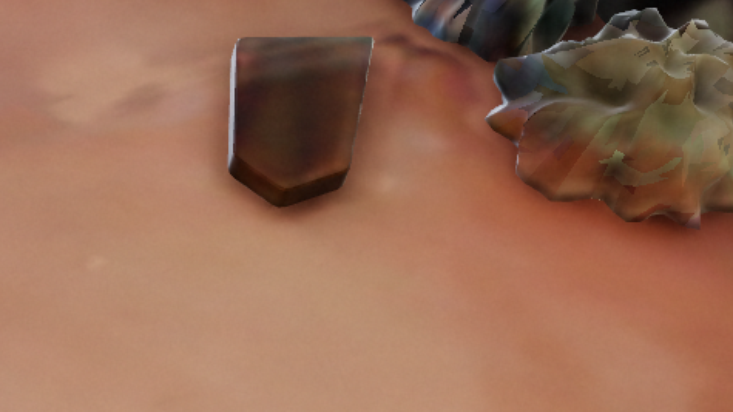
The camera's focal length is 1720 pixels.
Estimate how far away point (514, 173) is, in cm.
57.8
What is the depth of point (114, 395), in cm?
44.4
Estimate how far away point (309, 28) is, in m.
0.61
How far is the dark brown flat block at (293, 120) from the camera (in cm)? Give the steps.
Real span ≈ 4.3 cm
Endpoints: (230, 119), (357, 123)
Span in pixels = √((357 - 230)² + (123 - 119)²) = 127 px
Depth = focal length × real span / span in pixels = 1720 × 4.3 / 127 = 58.2 cm
